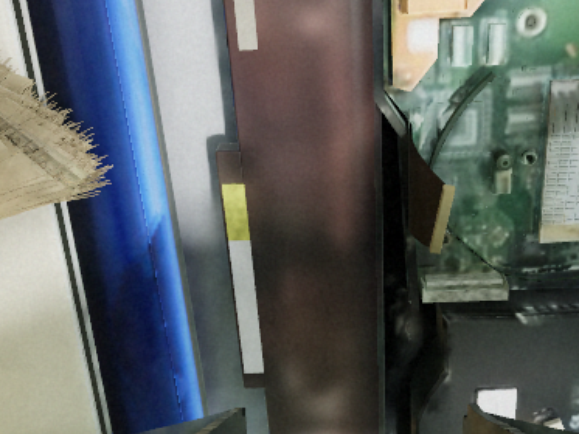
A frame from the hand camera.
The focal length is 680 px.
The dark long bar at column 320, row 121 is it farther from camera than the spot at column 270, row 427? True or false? False.
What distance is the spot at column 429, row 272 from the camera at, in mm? 242mm.
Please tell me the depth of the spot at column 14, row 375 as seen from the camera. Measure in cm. 22.5cm.
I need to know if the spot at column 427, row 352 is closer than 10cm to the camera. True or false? False.
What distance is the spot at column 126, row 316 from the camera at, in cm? 23.8cm.
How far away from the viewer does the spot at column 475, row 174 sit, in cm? 22.5cm.
